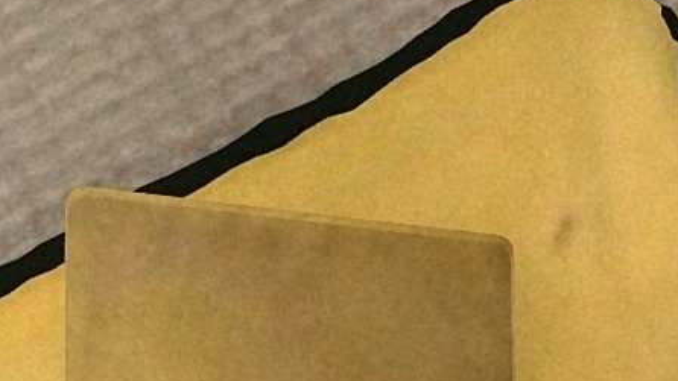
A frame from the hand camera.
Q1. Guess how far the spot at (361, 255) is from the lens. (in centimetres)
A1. 12.2

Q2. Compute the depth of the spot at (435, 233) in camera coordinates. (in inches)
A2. 4.9

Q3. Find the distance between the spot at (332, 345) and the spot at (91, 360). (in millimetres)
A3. 37

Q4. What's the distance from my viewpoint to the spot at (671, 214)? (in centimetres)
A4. 20.6

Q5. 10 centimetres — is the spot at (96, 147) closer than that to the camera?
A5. no

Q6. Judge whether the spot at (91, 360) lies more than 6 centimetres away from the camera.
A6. yes

